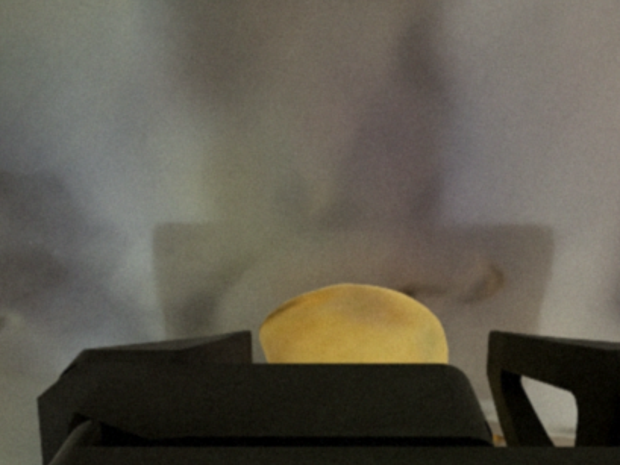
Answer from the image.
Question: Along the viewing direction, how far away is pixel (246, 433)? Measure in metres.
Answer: The range from the camera to pixel (246, 433) is 0.092 metres.

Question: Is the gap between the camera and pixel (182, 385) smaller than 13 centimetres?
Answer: yes

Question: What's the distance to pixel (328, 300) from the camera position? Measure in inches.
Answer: Relative to the camera, pixel (328, 300) sits at a depth of 7.1 inches.

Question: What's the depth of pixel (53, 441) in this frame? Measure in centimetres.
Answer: Looking through the camera, pixel (53, 441) is about 10.0 centimetres away.

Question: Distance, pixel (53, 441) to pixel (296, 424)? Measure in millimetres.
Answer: The distance from pixel (53, 441) to pixel (296, 424) is 40 millimetres.

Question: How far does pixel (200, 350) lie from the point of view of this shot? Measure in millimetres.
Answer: The range from the camera to pixel (200, 350) is 126 millimetres.

